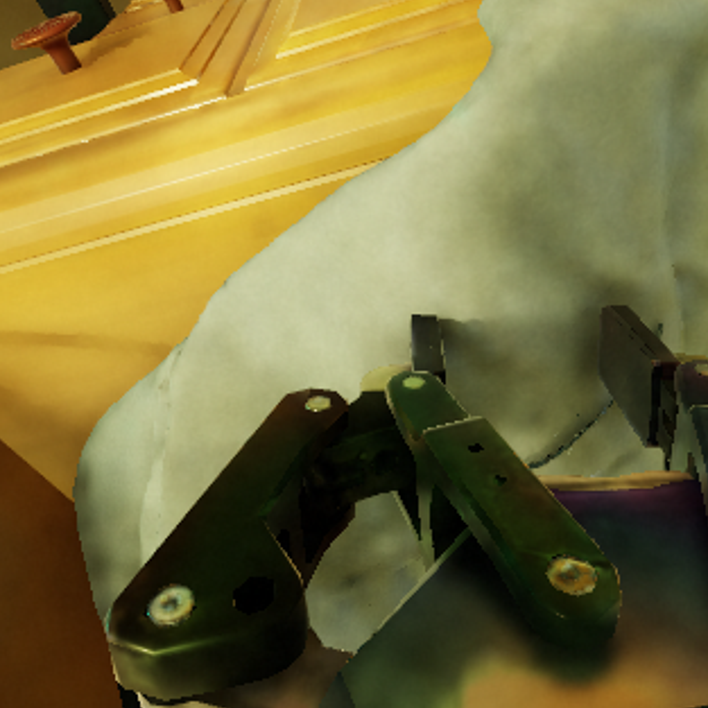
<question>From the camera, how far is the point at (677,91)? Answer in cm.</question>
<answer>16</answer>
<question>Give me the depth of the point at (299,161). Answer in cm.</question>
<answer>20</answer>
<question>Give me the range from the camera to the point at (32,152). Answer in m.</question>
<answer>0.24</answer>
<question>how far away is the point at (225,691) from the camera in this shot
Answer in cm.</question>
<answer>8</answer>
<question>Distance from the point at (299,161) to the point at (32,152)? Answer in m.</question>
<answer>0.11</answer>
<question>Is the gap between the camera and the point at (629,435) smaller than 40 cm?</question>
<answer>yep</answer>
